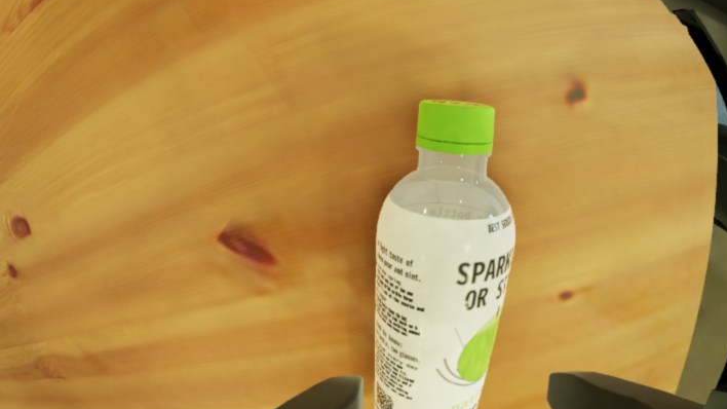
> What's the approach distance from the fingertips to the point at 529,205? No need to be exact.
4 cm
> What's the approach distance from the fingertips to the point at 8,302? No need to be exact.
9 cm
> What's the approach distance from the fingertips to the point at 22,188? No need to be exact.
4 cm
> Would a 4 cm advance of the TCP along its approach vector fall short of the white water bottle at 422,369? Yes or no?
no
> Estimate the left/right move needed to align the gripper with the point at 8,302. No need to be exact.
left 40 cm
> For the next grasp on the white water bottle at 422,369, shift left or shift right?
left
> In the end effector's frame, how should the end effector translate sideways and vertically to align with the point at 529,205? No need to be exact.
right 5 cm, up 8 cm
